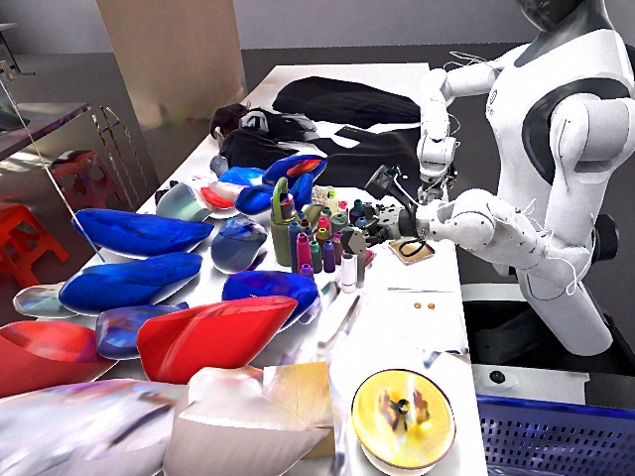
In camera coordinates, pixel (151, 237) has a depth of 120.5 cm.
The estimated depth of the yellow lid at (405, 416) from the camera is 72.3 cm.
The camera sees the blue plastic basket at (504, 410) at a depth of 117.7 cm.
